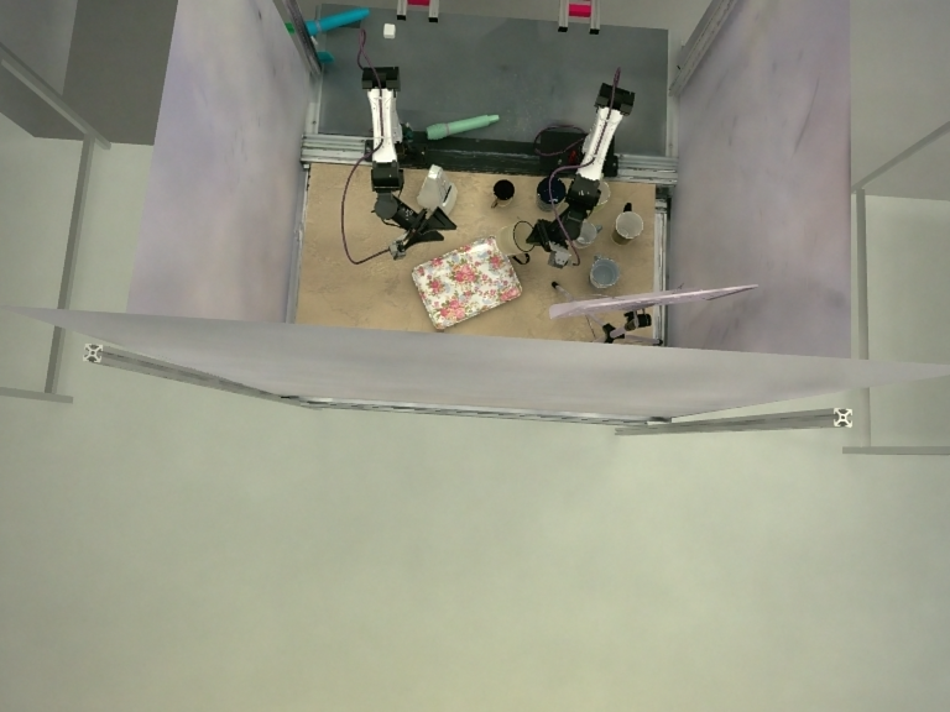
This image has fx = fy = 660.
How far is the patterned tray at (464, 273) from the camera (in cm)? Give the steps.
Physical span ≈ 29.8 cm
Edges: (423, 300), (510, 263)
Span in the image = √((510 - 423)² + (300 - 263)²) = 95 px
Depth = focal length · physical span / span in the image = 660 · 29.8 / 95 = 207.0 cm
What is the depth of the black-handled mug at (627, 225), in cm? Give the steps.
Physical span ≈ 10.5 cm
Edges: (617, 244), (635, 214)
Span in the image = √((635 - 617)² + (244 - 214)²) = 35 px
Depth = focal length · physical span / span in the image = 660 · 10.5 / 35 = 198.0 cm
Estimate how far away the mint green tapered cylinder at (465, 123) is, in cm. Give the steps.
Physical span ≈ 23.7 cm
Edges: (427, 133), (498, 116)
Span in the image = √((498 - 427)² + (133 - 116)²) = 73 px
Depth = focal length · physical span / span in the image = 660 · 23.7 / 73 = 214.3 cm
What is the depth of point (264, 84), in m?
1.732
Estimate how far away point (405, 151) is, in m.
2.096
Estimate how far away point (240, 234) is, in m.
1.624
